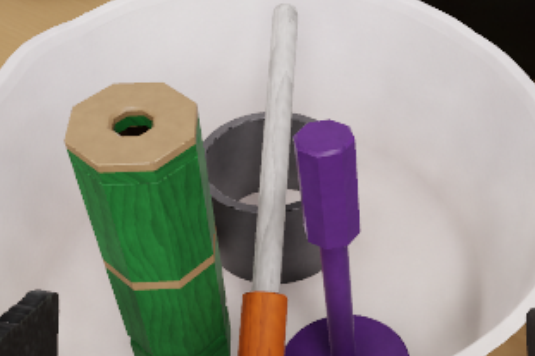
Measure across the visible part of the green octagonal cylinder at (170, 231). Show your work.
Real size ≈ 3.9 cm
Opposite edges: (98, 242), (214, 225)
Size in pixels = √((214 − 98)² + (242 − 225)²) = 117 px
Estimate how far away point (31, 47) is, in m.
0.317
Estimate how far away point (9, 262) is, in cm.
31.1
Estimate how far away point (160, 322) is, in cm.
28.1
